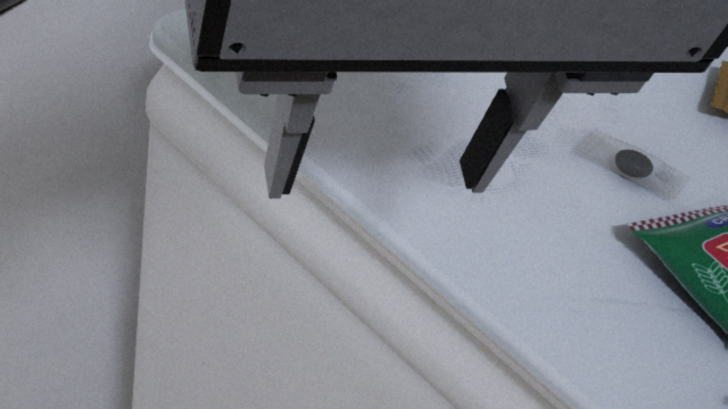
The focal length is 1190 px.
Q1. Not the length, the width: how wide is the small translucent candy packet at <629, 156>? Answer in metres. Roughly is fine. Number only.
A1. 0.02

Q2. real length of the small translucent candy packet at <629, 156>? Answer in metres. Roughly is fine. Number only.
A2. 0.06

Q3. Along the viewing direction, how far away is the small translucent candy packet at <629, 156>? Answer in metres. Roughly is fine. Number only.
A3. 0.61

